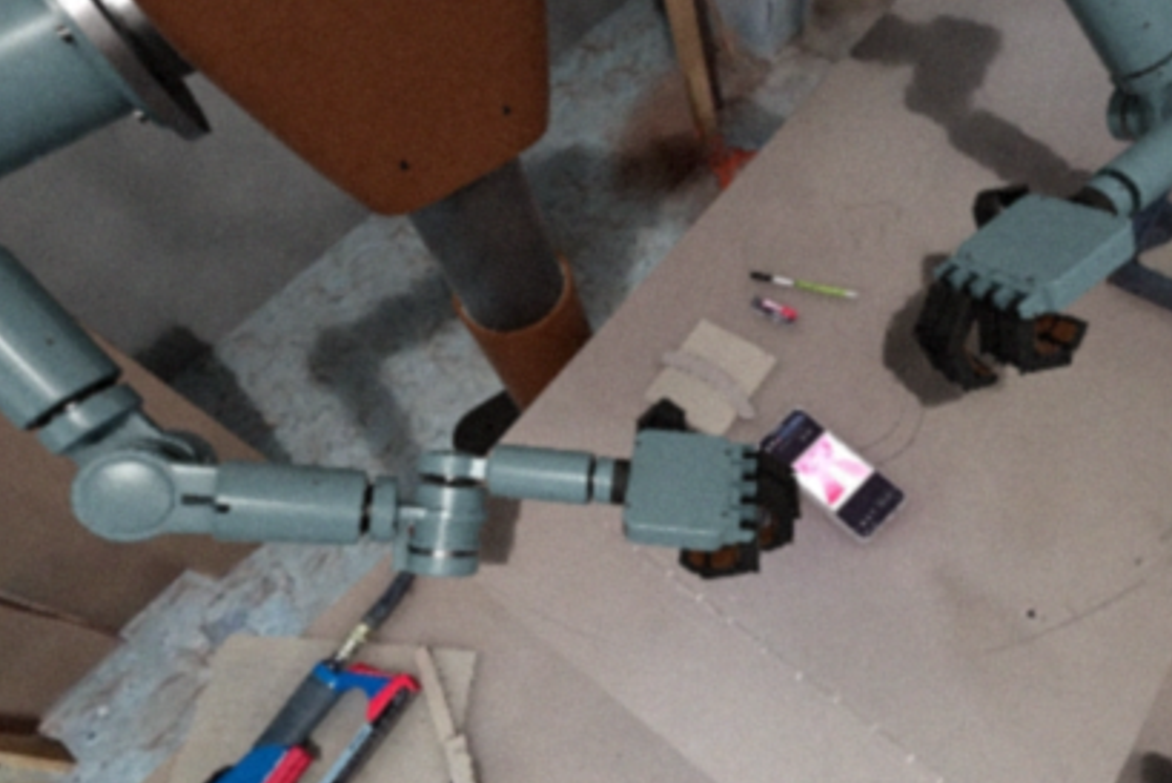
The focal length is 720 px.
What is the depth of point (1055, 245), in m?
0.570
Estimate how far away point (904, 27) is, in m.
1.107
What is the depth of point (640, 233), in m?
2.056
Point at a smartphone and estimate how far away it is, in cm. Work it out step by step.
Pixel: (841, 480)
Opposite edges: (776, 424), (887, 521)
Span in the image = sqrt((887 - 776)**2 + (521 - 424)**2) = 147 px
Actual span ~ 16.0 cm
Distance from the camera = focal length * actual span / span in the image = 720 * 16.0 / 147 = 78.4 cm
